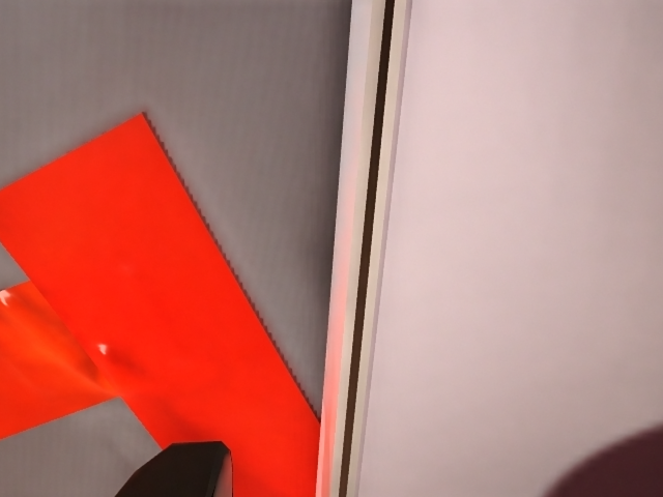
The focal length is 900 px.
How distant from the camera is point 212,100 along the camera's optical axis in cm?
7.6

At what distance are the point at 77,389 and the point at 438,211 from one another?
71mm

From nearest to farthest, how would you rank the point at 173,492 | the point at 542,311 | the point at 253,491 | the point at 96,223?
1. the point at 542,311
2. the point at 173,492
3. the point at 96,223
4. the point at 253,491

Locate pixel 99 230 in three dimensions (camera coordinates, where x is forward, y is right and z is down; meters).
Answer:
(0.084, -0.021, -0.002)

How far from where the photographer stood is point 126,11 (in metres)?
0.071

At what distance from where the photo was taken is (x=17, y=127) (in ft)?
0.256

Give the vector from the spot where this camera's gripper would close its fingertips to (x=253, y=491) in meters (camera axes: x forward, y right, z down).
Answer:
(0.035, -0.017, 0.013)

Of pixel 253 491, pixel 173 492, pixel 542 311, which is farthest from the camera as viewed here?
pixel 253 491

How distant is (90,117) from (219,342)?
2.7 centimetres

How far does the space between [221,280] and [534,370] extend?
0.165 feet

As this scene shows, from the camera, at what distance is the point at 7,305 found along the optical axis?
90 mm

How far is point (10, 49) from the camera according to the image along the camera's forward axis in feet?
0.242

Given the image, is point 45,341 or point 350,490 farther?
point 45,341

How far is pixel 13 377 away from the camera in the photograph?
0.096 metres

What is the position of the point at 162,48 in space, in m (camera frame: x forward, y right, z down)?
(0.073, -0.014, -0.016)

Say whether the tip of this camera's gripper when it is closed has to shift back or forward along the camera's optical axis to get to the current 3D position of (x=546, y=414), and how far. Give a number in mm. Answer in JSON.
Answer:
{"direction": "back", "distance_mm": 29}

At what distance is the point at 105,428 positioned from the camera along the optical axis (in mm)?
101

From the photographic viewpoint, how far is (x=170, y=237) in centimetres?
8.4

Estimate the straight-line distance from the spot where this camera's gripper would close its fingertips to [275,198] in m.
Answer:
0.026

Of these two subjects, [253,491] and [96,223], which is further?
[253,491]

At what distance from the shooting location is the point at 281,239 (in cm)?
8.4

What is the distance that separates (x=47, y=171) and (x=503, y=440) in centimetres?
5.2

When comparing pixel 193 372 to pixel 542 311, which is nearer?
pixel 542 311

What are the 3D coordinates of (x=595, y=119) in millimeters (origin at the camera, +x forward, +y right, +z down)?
(33, 10, -5)

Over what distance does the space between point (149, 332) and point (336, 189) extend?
0.025 m
